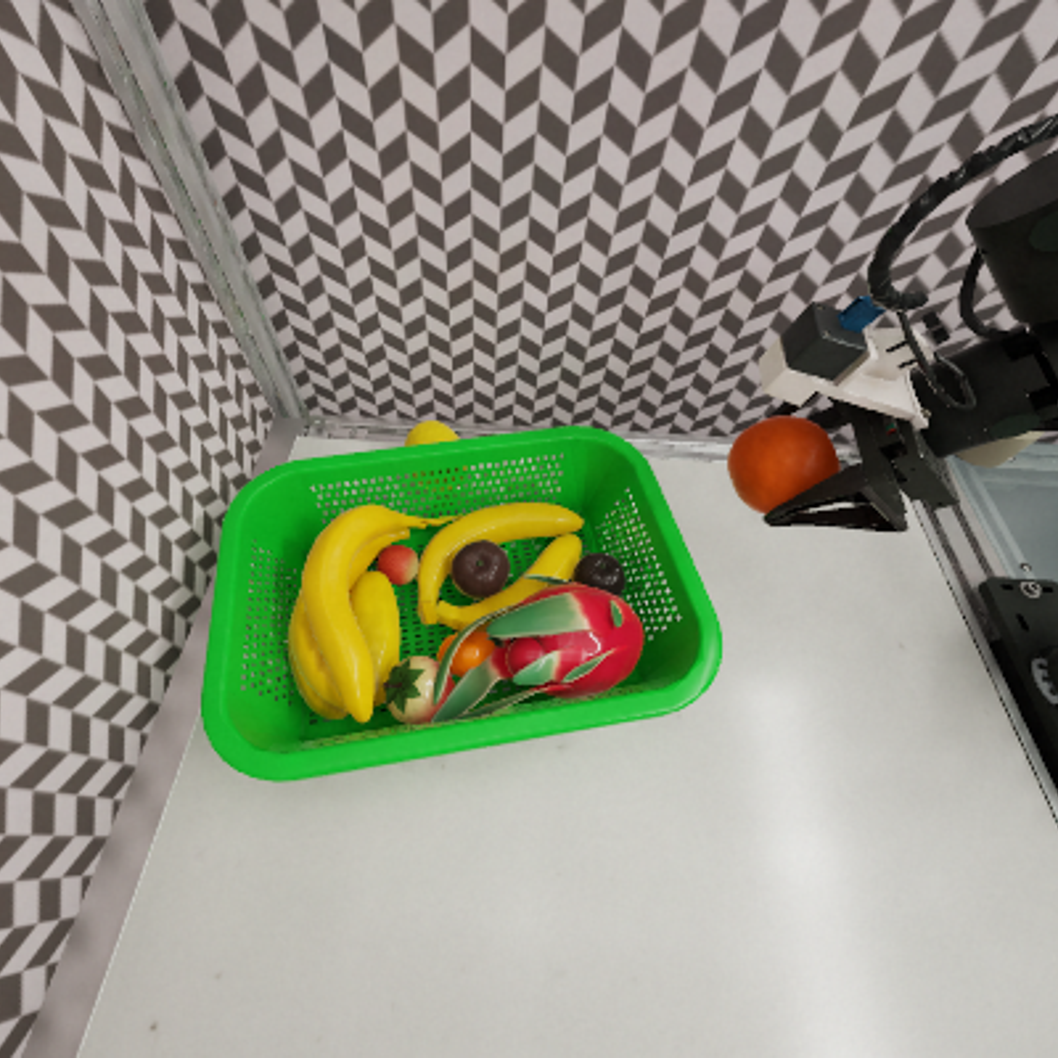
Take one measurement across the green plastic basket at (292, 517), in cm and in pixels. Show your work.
Real span ≈ 37.0 cm
Opposite edges: (209, 636), (689, 551)
Apparent span = sqrt((689 - 209)^2 + (636 - 551)^2) = 487 px
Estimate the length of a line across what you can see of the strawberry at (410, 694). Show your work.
Real span ≈ 5.1 cm
Opposite edges: (394, 715), (437, 661)
Apparent span = sqrt((437 - 394)^2 + (715 - 661)^2) = 69 px
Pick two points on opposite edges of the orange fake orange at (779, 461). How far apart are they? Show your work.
Real span ≈ 5.7 cm
Opposite edges: (757, 423), (798, 492)
Apparent span = sqrt((798 - 757)^2 + (492 - 423)^2) = 80 px
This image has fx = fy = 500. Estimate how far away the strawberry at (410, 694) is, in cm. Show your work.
Depth = focal length * real span / apparent span = 500 * 5.1 / 69 = 37.0 cm
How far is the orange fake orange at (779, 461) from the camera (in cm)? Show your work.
Depth = focal length * real span / apparent span = 500 * 5.7 / 80 = 35.6 cm
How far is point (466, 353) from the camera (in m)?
0.567
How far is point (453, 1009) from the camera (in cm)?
33.4
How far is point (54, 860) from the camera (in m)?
0.349
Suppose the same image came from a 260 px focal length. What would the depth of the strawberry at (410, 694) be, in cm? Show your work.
Depth = focal length * real span / apparent span = 260 * 5.1 / 69 = 19.2 cm
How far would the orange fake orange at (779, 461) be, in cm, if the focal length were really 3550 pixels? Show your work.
Depth = focal length * real span / apparent span = 3550 * 5.7 / 80 = 252.9 cm
